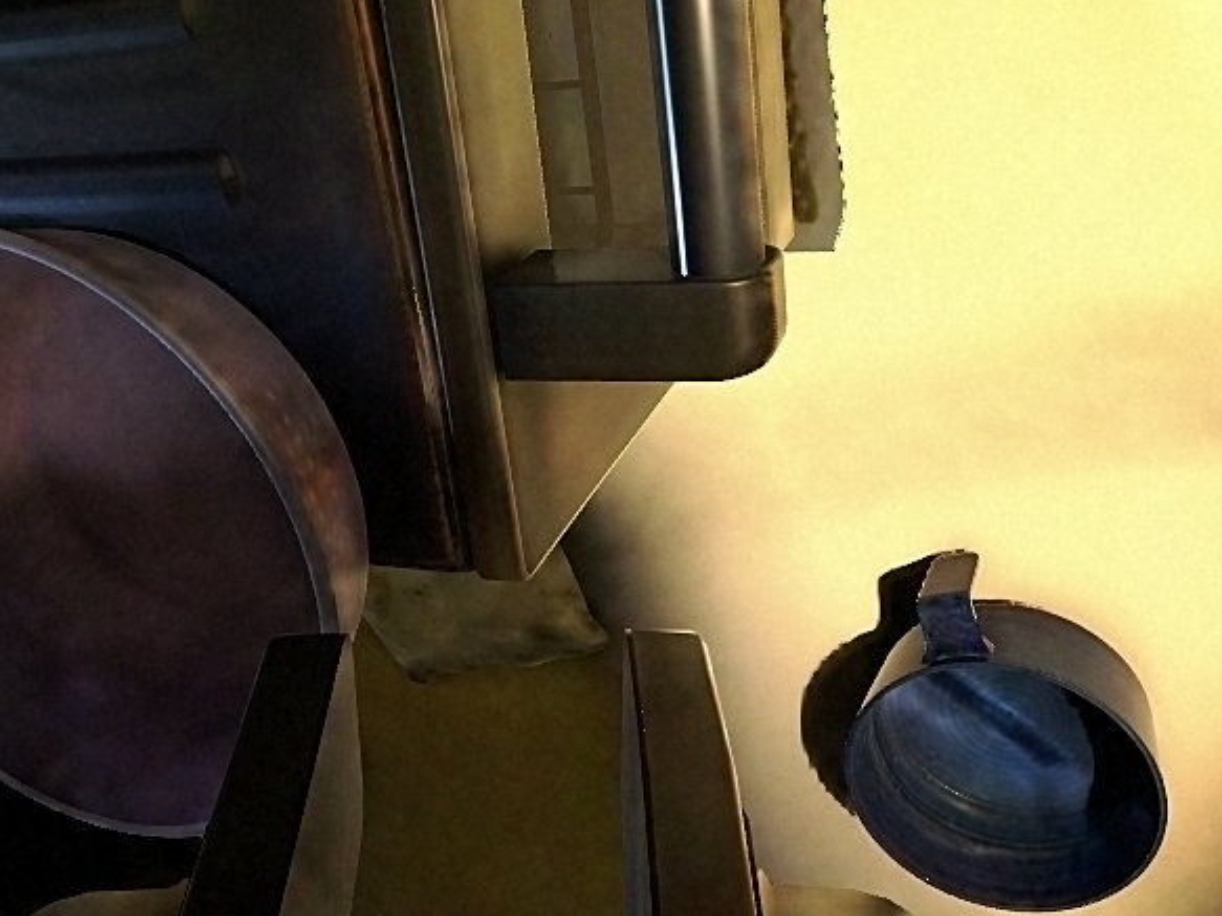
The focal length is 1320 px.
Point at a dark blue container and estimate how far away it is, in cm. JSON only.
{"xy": [937, 747], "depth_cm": 52.0}
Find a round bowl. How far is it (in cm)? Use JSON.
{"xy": [63, 520], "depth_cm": 27.3}
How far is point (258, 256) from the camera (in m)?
0.233
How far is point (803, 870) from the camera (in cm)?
57.9
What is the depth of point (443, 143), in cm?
21.2
